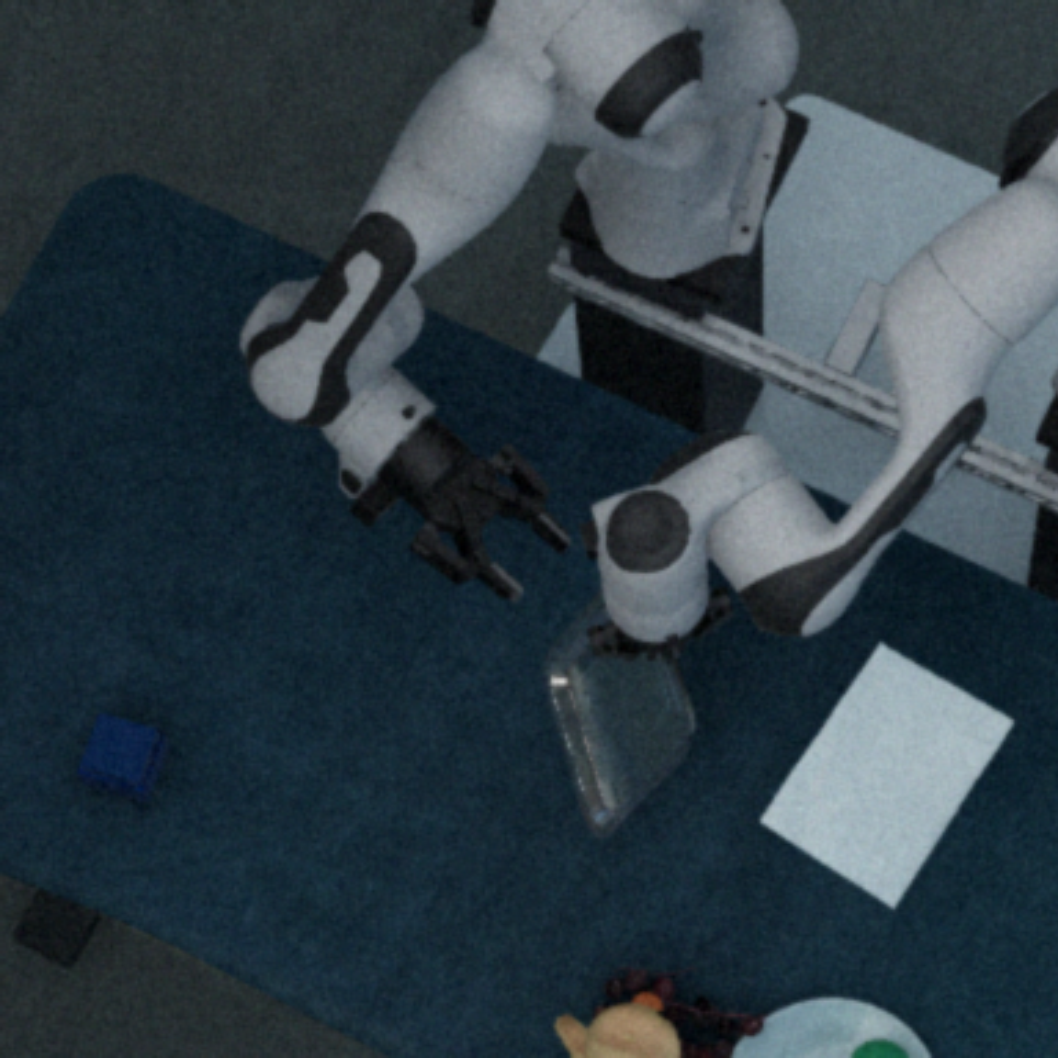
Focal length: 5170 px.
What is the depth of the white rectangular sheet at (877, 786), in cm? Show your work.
True span: about 20.9 cm
Edge pixels: (826, 865), (946, 680)
Apparent span = sqrt((946 - 826)^2 + (865 - 680)^2) = 221 px
Distance from the camera = focal length * true span / apparent span = 5170 * 20.9 / 221 = 488.9 cm
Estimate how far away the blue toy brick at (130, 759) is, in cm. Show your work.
True span: about 6.9 cm
Edge pixels: (88, 745), (159, 769)
Apparent span = sqrt((159 - 88)^2 + (769 - 745)^2) = 75 px
Distance from the camera = focal length * true span / apparent span = 5170 * 6.9 / 75 = 475.6 cm
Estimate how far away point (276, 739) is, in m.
4.802
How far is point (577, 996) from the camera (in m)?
4.720
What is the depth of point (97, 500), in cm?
488.1
